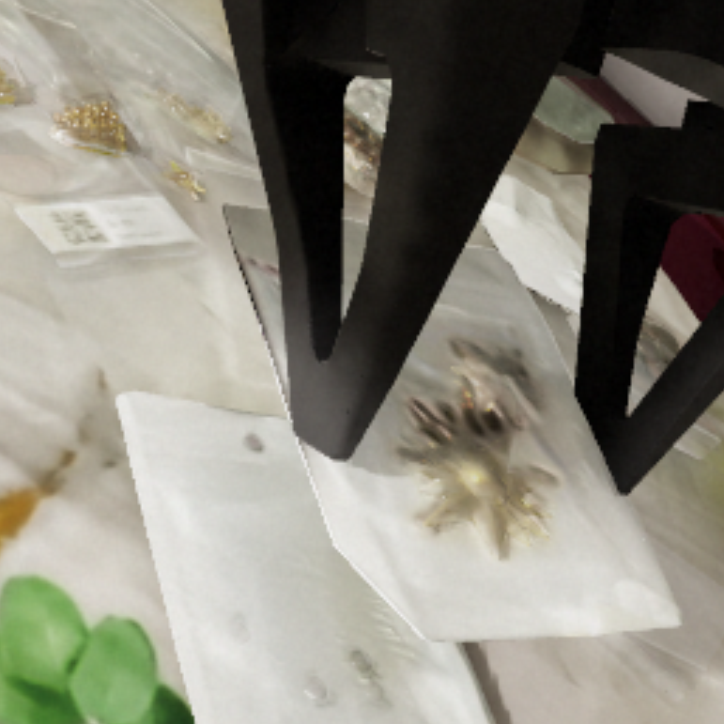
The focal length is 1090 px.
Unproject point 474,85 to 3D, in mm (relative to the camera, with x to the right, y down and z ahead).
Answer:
(14, -34, 143)

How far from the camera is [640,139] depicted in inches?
9.23

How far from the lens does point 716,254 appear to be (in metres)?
1.476

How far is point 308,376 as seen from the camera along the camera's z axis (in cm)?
18.0

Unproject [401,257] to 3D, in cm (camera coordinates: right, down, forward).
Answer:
(0.6, -1.4, 15.6)

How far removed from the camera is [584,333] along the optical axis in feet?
0.770

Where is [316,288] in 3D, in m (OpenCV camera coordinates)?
(-0.007, -0.011, 0.180)

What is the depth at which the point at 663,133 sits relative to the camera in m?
0.230

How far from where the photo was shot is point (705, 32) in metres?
0.162

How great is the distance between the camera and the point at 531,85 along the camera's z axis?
14.7 cm

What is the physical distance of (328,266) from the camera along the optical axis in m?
0.182

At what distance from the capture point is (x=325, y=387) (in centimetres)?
17.5
